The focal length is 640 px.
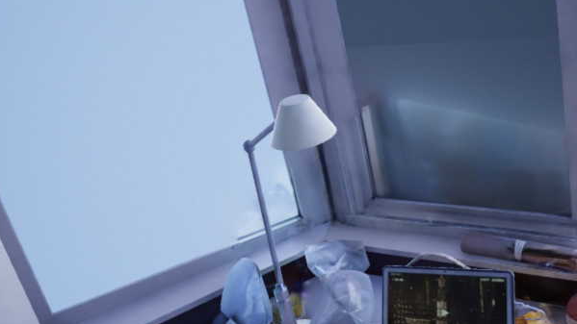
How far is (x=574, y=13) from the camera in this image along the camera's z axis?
1164mm

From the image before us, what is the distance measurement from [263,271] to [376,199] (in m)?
0.34

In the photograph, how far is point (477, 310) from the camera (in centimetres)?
115.1

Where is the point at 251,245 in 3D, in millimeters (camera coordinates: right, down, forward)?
(-95, 218, 1681)

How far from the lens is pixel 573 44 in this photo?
1189 millimetres

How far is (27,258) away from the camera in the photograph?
150.0 centimetres

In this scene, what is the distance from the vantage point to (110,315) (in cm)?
157.8

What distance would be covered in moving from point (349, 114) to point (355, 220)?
30.0 centimetres

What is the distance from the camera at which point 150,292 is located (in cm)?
162.4

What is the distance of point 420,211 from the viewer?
1.56 meters

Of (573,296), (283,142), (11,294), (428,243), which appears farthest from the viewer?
(428,243)

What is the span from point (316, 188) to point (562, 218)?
61.0cm

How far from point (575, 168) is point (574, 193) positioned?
5.9 cm

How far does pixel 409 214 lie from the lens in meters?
1.58

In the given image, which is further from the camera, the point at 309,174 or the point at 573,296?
the point at 309,174

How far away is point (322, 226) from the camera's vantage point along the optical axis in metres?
1.73

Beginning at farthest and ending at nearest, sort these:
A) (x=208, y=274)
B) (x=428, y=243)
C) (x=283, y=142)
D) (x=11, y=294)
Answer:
(x=208, y=274) → (x=428, y=243) → (x=11, y=294) → (x=283, y=142)

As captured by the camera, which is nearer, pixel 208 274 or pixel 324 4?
pixel 324 4

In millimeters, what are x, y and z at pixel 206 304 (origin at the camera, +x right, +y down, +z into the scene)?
(-201, 351, 1591)

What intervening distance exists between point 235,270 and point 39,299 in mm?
475

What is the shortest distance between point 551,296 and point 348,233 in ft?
1.67

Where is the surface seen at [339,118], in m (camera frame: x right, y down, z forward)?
(0.125, -0.106, 1.567)

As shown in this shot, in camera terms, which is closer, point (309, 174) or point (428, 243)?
point (428, 243)
